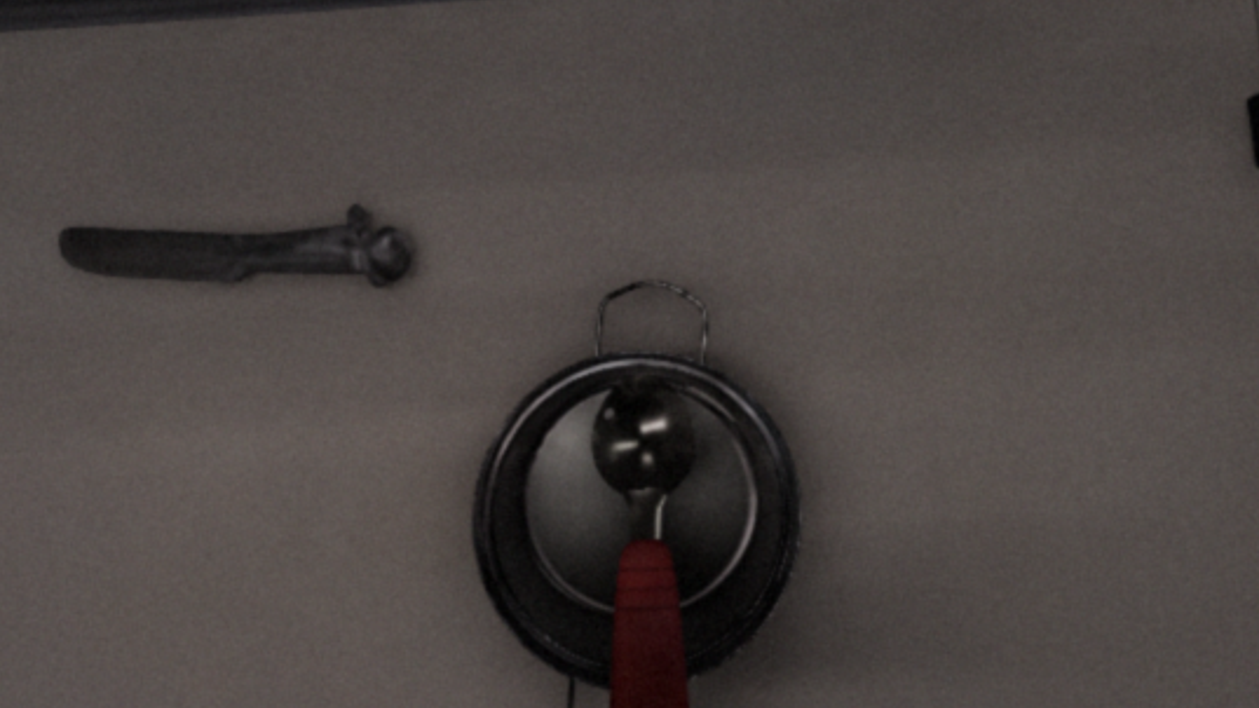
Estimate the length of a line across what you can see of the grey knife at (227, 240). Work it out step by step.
Actual span ≈ 12.7 cm
Endpoints: (58, 235), (410, 247)
Span in pixels = √((410 − 58)² + (247 − 235)²) = 352 px
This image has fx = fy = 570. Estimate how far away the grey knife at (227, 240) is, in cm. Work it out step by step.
Distance from the camera = focal length × actual span / span in pixels = 570 × 12.7 / 352 = 20.6 cm
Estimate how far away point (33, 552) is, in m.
0.199
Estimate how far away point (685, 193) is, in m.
0.208
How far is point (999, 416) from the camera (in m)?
0.205
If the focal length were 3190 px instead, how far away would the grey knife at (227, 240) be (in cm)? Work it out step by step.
Distance from the camera = focal length × actual span / span in pixels = 3190 × 12.7 / 352 = 115.1 cm
